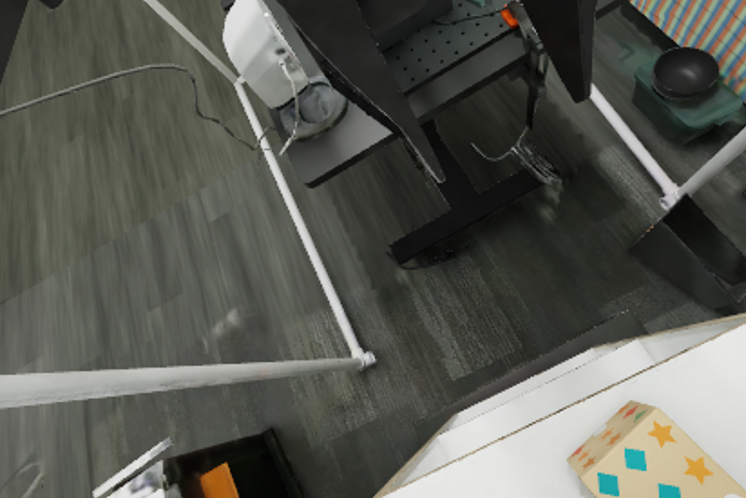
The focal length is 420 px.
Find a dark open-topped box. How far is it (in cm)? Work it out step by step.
Location: (707, 274)
Edges: (656, 221), (737, 302)
Apparent size = √((737 − 656)² + (302 − 221)²) = 115 px
True size ≈ 27.9 cm
Distance = focal length × true size ÷ apparent size = 420 × 27.9 ÷ 115 = 101.9 cm
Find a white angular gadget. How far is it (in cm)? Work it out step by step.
Location: (285, 86)
Edges: (225, 21), (322, 135)
Apparent size = √((322 − 225)² + (135 − 21)²) = 150 px
True size ≈ 21.2 cm
Distance = focal length × true size ÷ apparent size = 420 × 21.2 ÷ 150 = 59.4 cm
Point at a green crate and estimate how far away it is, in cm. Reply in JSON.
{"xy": [670, 118], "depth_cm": 128.5}
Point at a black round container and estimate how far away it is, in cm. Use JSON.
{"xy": [672, 66], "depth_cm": 128.0}
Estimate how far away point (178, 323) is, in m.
1.67
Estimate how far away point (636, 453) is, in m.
0.22
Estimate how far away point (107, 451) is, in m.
1.57
